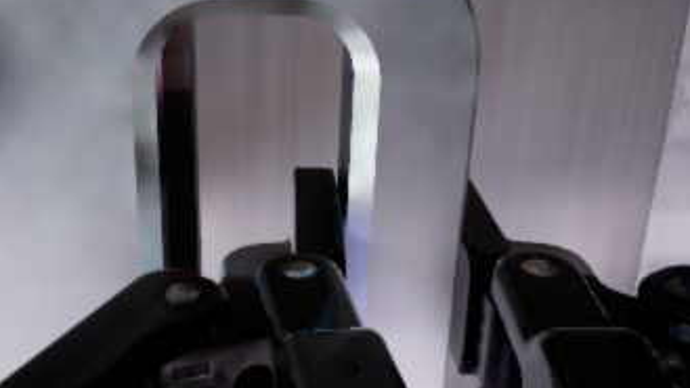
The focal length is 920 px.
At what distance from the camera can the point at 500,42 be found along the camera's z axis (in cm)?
93.1

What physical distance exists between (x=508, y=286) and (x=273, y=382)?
0.035 meters

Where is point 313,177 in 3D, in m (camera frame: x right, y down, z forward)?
(-0.006, -0.003, 0.164)

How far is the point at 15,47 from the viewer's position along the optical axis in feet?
0.408

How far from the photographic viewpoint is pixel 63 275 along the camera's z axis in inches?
5.52

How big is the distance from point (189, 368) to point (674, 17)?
0.911 meters

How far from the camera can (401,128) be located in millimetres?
137

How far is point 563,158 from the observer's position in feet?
3.259

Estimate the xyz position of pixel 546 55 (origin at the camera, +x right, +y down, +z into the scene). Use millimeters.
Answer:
(198, -138, 943)

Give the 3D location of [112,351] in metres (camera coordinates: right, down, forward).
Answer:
(-0.028, 0.019, 0.107)

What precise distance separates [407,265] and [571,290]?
0.093ft

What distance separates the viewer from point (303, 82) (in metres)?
0.923

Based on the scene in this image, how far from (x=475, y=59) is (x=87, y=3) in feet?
0.181

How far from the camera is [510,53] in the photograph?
937mm

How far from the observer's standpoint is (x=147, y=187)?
13.7 centimetres

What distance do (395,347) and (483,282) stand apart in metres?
0.021

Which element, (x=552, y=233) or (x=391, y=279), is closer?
(x=391, y=279)

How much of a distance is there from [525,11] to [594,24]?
71 mm

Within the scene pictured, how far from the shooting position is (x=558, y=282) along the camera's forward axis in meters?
0.129
